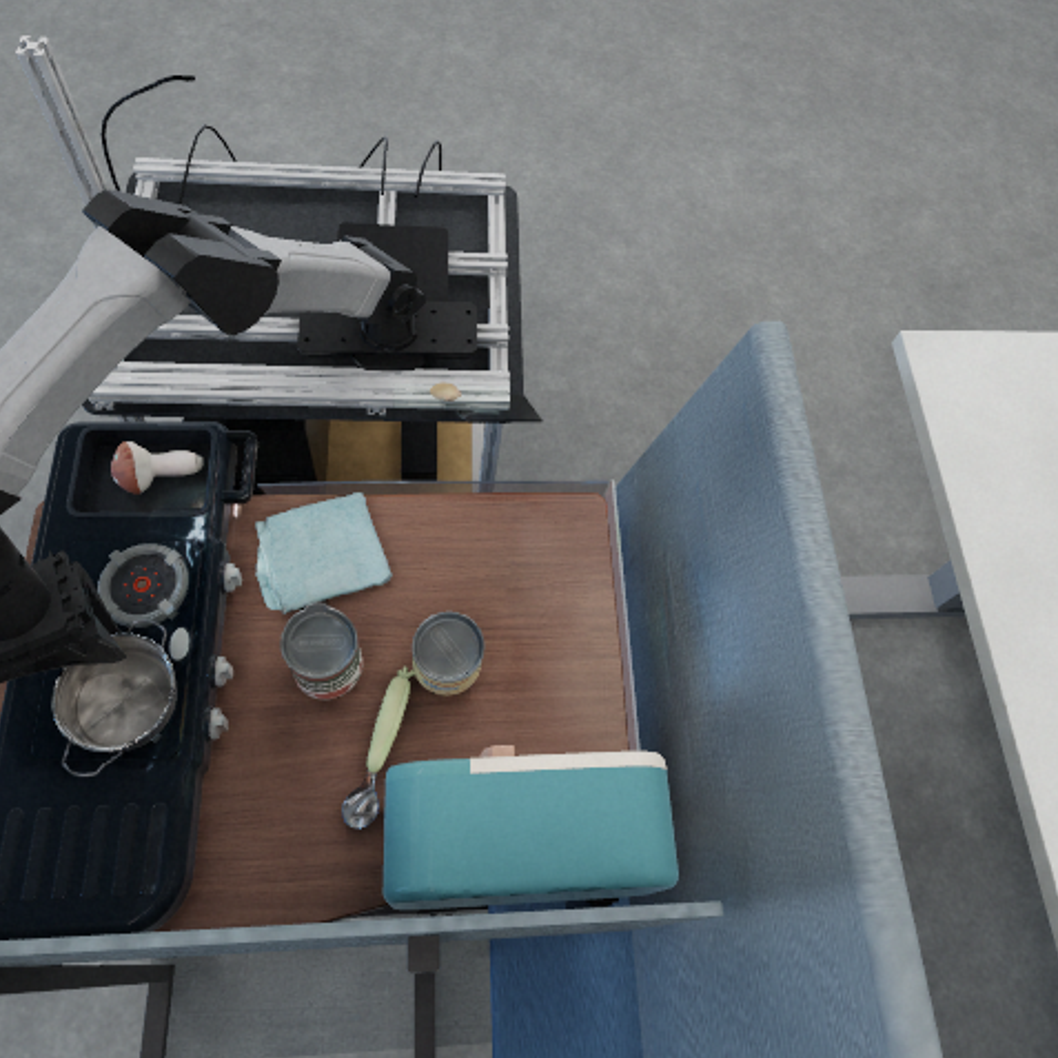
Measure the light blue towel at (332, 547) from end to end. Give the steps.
Physical size ~ 12.2 cm
Edge pixels: (257, 570), (376, 535)
Size in pixels = sqrt((376 - 257)**2 + (570 - 535)**2) = 124 px
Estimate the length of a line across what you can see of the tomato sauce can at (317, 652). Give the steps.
Physical size ~ 6.4 cm
Edge pixels: (290, 668), (356, 632)
Size in pixels = sqrt((356 - 290)**2 + (668 - 632)**2) = 75 px
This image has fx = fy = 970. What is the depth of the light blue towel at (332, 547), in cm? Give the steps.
Distance = focal length * physical size / size in pixels = 970 * 12.2 / 124 = 95.4 cm
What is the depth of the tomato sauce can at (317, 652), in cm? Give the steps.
Distance = focal length * physical size / size in pixels = 970 * 6.4 / 75 = 82.8 cm
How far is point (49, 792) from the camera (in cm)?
82.0
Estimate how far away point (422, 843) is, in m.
0.727
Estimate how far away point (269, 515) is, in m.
1.005
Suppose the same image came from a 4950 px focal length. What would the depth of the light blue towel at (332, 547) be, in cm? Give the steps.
Distance = focal length * physical size / size in pixels = 4950 * 12.2 / 124 = 487.0 cm
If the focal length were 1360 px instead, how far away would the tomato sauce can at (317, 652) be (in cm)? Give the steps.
Distance = focal length * physical size / size in pixels = 1360 * 6.4 / 75 = 116.1 cm
